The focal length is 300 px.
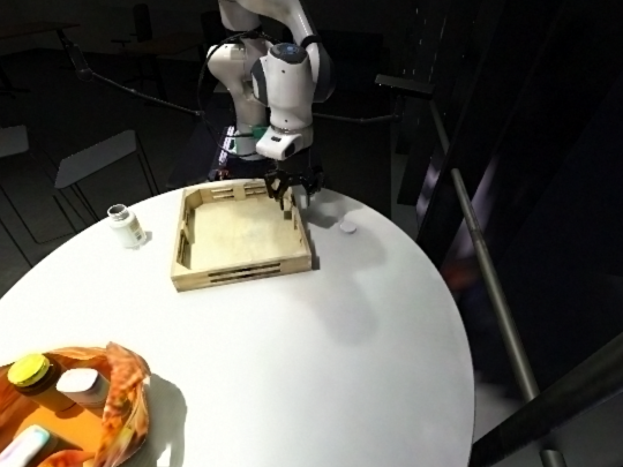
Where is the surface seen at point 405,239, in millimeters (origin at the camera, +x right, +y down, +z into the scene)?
(235, 14, 749)

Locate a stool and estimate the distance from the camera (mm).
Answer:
(84, 159), 1576 mm

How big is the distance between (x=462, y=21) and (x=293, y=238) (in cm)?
189.2

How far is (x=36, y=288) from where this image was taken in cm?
62.6

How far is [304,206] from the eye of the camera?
836mm

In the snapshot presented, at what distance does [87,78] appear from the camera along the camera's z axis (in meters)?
0.804

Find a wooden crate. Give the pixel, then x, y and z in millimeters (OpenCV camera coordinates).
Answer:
(230, 246), at (-194, 30, 718)

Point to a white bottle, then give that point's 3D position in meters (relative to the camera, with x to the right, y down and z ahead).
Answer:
(119, 216), at (-0.418, -0.038, 0.656)

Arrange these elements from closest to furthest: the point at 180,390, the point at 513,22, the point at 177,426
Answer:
the point at 177,426, the point at 180,390, the point at 513,22

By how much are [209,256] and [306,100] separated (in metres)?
0.400

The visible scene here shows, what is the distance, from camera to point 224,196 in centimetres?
84.1

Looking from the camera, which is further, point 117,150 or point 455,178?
point 117,150

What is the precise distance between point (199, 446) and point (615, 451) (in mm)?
680

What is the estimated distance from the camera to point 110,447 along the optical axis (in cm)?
33.7

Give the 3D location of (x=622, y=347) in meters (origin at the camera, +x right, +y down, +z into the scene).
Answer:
(0.418, 0.154, 0.403)

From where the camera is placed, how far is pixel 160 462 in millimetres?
421

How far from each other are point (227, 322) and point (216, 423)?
16.8 cm

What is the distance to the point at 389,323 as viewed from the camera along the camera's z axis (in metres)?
0.580

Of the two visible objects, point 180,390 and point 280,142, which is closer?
point 180,390

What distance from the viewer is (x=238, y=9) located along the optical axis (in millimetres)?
847
